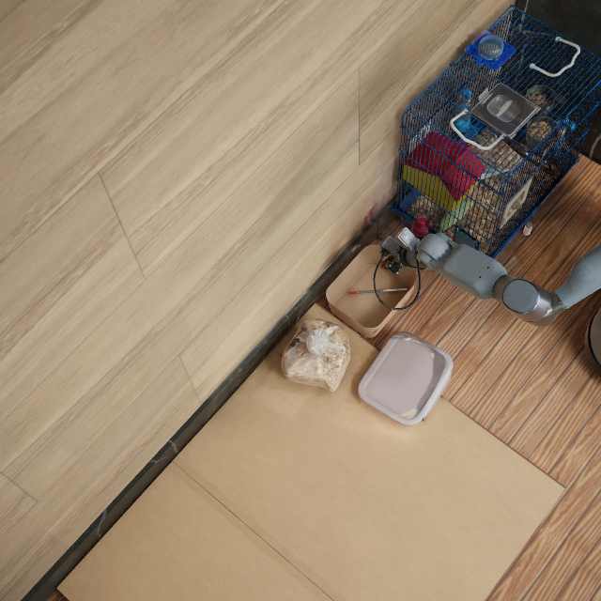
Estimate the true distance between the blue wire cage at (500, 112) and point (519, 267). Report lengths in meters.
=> Approx. 0.61 m.
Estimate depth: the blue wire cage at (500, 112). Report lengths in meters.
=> Approx. 2.44 m.
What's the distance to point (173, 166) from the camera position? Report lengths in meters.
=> Approx. 1.75 m.
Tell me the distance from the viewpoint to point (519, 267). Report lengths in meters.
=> Approx. 2.87 m.
